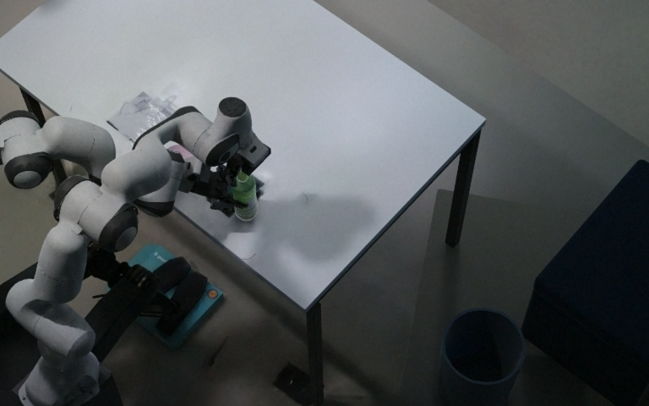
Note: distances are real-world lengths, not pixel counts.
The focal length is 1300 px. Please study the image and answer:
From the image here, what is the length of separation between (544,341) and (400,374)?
1.584 ft

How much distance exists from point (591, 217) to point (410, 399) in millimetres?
830

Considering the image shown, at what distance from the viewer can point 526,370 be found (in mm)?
4304

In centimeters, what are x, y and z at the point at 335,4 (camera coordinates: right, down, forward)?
(4.4, -77.0, 506.2)

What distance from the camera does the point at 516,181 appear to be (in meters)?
4.668

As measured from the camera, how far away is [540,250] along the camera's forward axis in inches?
178.19

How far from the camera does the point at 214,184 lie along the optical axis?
360.7 cm

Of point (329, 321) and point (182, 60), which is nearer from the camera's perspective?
point (182, 60)

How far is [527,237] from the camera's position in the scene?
455.2 cm

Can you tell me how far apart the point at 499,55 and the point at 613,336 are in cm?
141.9

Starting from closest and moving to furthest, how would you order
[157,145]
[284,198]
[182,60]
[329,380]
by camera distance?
[157,145]
[284,198]
[182,60]
[329,380]

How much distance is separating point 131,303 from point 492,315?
3.669 feet

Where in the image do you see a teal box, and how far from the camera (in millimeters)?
(213,295), 4389 millimeters

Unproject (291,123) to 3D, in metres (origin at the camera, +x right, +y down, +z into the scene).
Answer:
(-0.097, -0.236, 3.885)

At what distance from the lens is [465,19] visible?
5.026m

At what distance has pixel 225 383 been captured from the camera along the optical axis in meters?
4.284

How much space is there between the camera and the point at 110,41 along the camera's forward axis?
403.4 cm

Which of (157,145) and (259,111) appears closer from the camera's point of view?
(157,145)

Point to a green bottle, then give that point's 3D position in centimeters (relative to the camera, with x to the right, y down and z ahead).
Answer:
(248, 196), at (-21.1, -1.8, 359.5)
